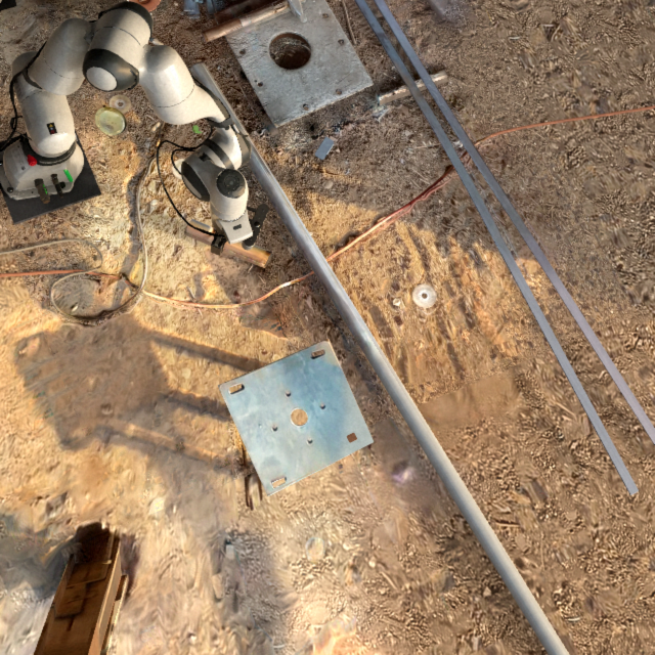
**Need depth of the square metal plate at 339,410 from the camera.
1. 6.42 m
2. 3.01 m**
2

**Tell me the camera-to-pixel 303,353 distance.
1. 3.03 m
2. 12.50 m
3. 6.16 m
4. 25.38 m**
1

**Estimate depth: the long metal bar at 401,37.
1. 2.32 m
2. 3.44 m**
2

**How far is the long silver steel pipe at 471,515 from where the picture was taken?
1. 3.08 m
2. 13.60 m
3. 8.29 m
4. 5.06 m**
1

